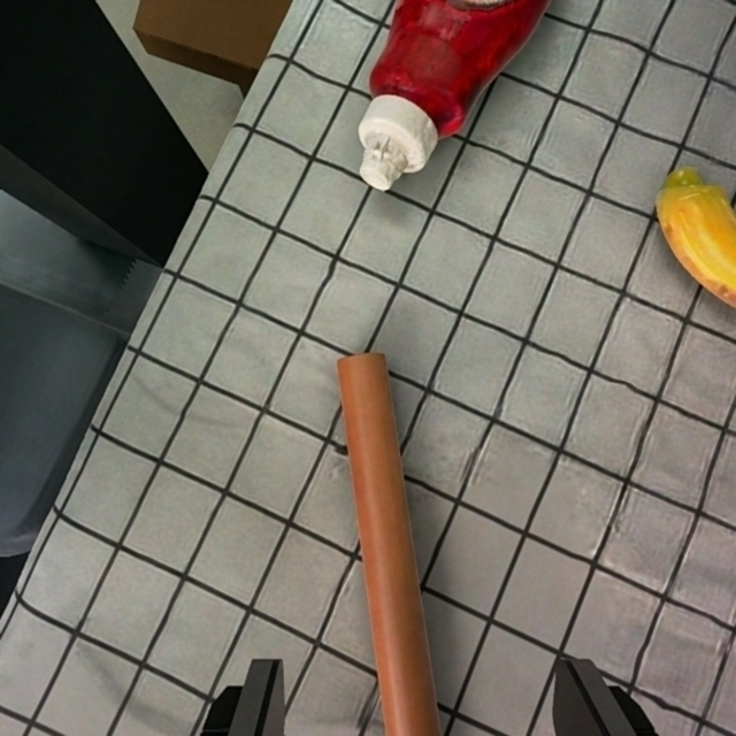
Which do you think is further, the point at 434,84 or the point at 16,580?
the point at 16,580

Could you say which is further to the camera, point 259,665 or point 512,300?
point 512,300

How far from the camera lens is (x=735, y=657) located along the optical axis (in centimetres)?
23.9

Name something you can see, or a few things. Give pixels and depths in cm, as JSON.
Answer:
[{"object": "reddish-brown rod", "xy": [397, 642], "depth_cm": 21.8}, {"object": "yellow banana", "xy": [712, 255], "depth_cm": 24.1}]

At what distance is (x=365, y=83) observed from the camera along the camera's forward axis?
278 mm

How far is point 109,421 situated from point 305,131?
0.642 ft

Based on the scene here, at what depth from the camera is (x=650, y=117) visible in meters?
0.276

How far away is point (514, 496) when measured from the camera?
25.0 cm

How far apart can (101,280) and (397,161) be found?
0.525m

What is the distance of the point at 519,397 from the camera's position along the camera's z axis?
25.7 cm

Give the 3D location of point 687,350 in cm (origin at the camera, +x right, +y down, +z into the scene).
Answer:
(17.4, -1.0, 25.9)

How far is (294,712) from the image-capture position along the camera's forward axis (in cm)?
23.9

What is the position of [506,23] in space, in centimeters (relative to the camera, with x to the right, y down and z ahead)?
(6.9, -17.2, 23.7)

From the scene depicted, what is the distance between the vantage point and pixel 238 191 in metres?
0.269

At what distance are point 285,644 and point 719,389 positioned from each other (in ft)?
0.873

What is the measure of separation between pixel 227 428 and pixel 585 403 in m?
0.194

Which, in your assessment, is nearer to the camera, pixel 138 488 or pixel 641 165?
pixel 138 488

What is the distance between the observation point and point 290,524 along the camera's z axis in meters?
0.250
